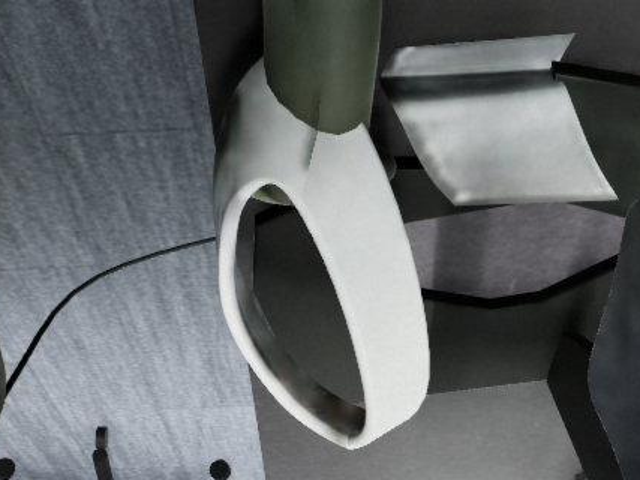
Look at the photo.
Pixel column 387, row 105 — depth? Answer: 0.226 m
Let me know whether pixel column 477, row 336 is farther from the camera than 0.1 m. Reply YES or NO. Answer: YES
Say whether pixel column 200, row 14 sits closer to the lens than pixel column 481, row 434 does. Reply YES or NO. Answer: YES
What's the distance between pixel column 481, row 434 and pixel column 120, row 150? Answer: 1.199 m
Which one is more distant from the lens: pixel column 120, row 150 or pixel column 493, row 21? Answer: Pixel column 120, row 150
Could you estimate how far pixel column 287, row 471 is from the camera? Answer: 0.414 m
Could you work out the distance between pixel column 387, row 105 and pixel column 287, row 471? Answer: 0.235 m
